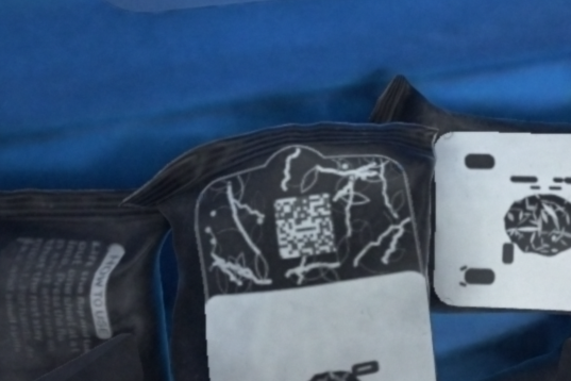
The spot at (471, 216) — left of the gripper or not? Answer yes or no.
no
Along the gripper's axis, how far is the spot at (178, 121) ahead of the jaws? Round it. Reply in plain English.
Only counting the approach direction, the spot at (178, 121) is forward of the fingertip plane by 3 inches.
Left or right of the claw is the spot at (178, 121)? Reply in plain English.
The spot at (178, 121) is positioned to the gripper's left.
